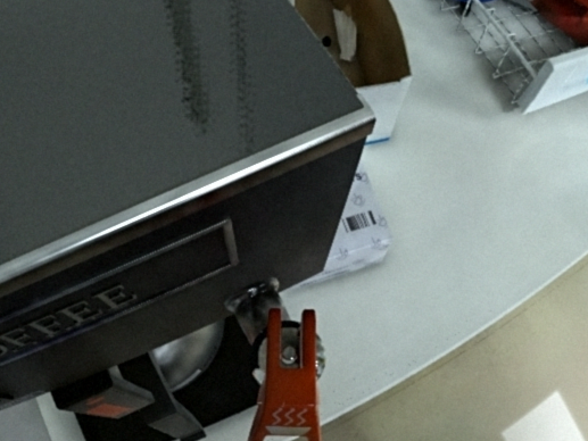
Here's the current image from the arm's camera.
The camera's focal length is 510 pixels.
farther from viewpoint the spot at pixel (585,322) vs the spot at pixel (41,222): spot at pixel (585,322)
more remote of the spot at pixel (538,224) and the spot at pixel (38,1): spot at pixel (538,224)
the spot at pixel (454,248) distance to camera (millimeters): 563
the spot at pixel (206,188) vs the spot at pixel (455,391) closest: spot at pixel (206,188)
